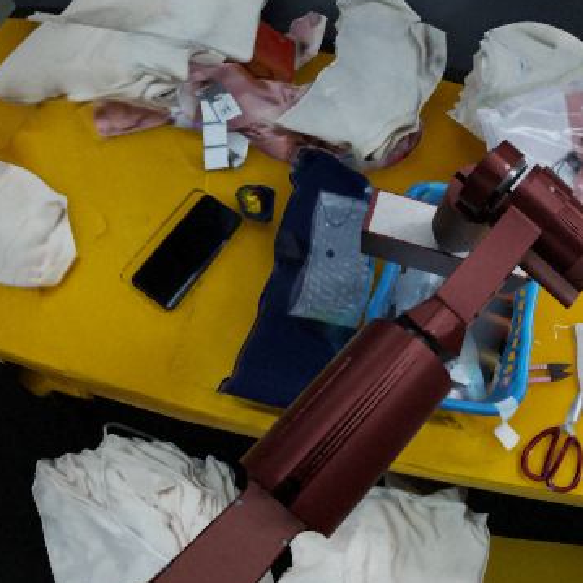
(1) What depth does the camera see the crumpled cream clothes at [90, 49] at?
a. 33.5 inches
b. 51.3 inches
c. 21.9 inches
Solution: a.
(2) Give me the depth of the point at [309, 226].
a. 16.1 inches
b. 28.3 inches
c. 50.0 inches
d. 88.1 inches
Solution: b.
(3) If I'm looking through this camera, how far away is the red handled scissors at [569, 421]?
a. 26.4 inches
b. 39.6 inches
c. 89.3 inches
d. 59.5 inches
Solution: a.
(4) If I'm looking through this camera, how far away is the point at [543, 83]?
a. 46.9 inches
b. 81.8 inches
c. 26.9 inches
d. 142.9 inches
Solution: c.
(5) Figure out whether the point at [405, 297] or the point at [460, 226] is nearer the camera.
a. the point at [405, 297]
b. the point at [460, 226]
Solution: b.
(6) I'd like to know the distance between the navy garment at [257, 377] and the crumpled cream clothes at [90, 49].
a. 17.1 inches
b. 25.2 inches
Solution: b.
